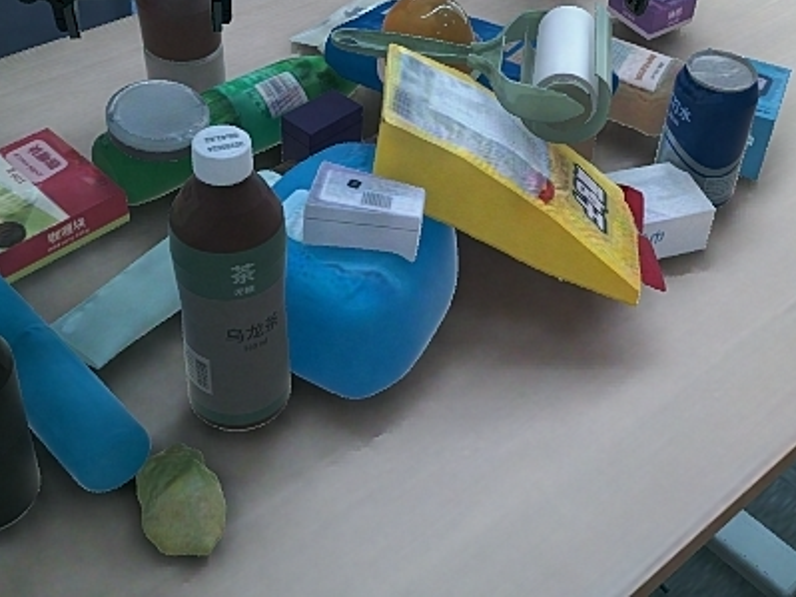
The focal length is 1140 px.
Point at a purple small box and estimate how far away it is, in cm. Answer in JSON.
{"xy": [677, 4], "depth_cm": 109.0}
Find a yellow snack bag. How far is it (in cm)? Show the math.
Pixel: (481, 184)
Edges: (383, 102), (665, 291)
Apparent span = √((665 − 383)² + (291 − 102)²) = 339 px
True span ≈ 22.8 cm
Depth = focal length × true span ÷ apparent span = 1140 × 22.8 ÷ 339 = 76.7 cm
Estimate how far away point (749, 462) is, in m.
0.729
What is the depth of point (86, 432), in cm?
64.2
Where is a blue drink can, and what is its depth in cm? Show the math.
Pixel: (711, 150)
Edges: (692, 179), (727, 52)
Apparent span = √((727 − 692)² + (179 − 52)²) = 132 px
True span ≈ 10.2 cm
Depth = focal length × true span ÷ apparent span = 1140 × 10.2 ÷ 132 = 88.1 cm
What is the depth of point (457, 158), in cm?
72.6
